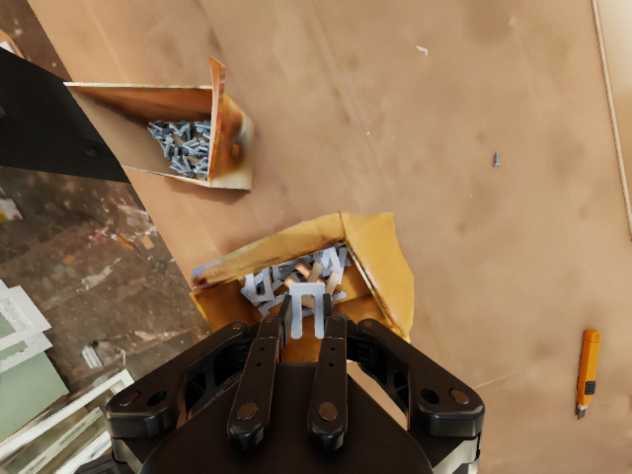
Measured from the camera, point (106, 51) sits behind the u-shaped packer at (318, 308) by 2.3 inches.
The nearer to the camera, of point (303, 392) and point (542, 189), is point (303, 392).
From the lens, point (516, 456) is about 11.9 inches away.
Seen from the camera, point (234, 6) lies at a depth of 8.2 inches.
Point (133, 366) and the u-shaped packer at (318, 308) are 68.8 inches apart.
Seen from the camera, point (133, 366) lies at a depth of 46.7 inches.
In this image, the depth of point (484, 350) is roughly 10.7 inches.
